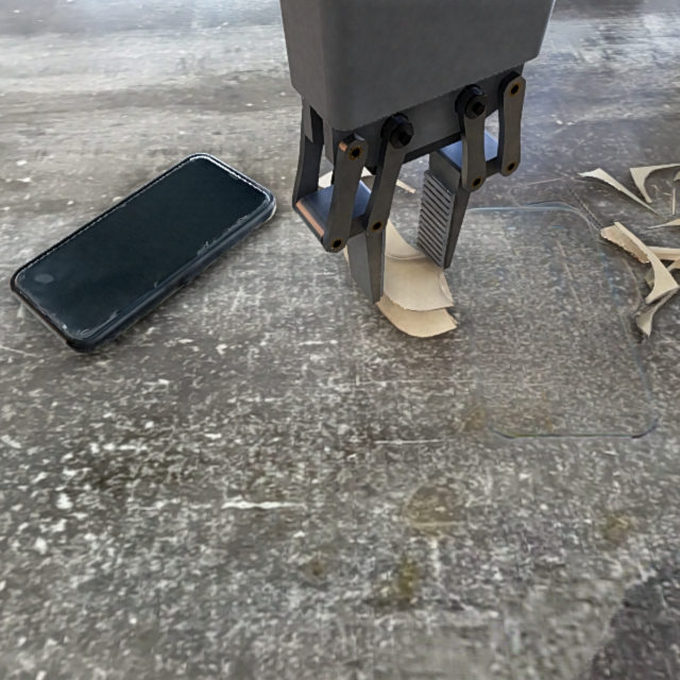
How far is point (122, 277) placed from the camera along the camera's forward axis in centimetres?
33.0

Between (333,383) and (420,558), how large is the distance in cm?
9.7

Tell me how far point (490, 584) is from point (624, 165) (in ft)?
0.98

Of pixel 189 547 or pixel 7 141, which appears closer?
pixel 189 547

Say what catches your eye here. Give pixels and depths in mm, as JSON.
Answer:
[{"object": "tan offcut", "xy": [664, 276], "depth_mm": 310}, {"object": "small offcut", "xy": [605, 175], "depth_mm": 375}, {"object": "thin offcut", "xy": [640, 179], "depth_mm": 374}, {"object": "black phone", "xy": [202, 219], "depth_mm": 355}]

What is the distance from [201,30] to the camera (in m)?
0.51

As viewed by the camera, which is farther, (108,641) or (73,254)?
(73,254)

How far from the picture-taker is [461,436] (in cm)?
27.9

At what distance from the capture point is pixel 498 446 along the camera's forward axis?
10.83 inches

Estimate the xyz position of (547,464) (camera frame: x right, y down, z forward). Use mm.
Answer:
(99, 59, 269)

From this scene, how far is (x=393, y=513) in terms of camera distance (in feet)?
0.85

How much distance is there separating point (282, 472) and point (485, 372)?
0.385 ft

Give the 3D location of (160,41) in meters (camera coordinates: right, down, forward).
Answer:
(-0.157, -0.262, 0.497)

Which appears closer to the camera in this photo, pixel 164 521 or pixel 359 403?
pixel 164 521

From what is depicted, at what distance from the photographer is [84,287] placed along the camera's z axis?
1.072 ft

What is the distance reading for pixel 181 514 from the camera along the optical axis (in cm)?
26.1

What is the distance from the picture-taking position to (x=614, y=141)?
0.40m

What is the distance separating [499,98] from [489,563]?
197 millimetres
